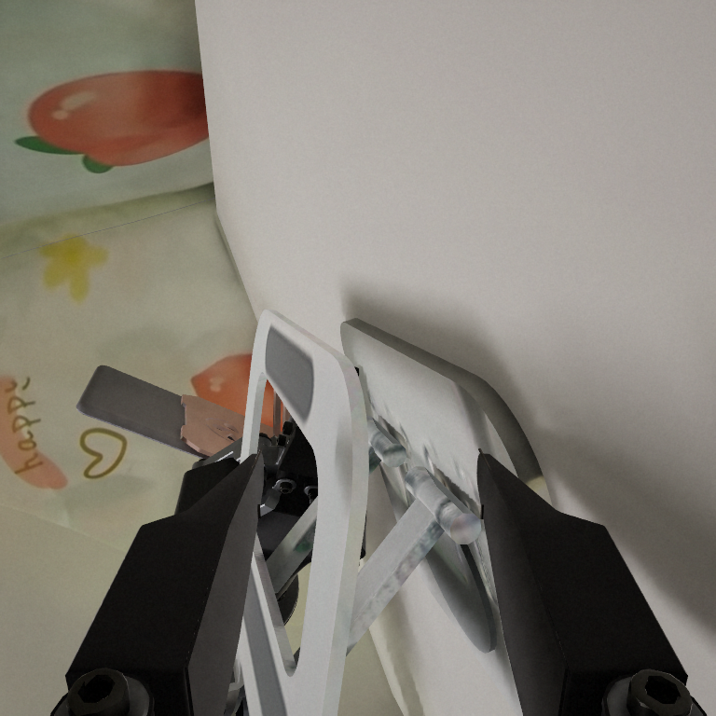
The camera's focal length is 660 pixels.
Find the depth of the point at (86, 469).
74.4 cm
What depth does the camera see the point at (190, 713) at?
7.1 cm
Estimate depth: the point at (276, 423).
61.0 cm
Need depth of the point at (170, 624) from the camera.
7.5 cm
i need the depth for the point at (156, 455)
75.7 cm
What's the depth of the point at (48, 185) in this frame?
63.3 cm
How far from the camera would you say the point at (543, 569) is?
8.4 cm
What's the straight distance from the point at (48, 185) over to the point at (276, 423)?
31.6 cm
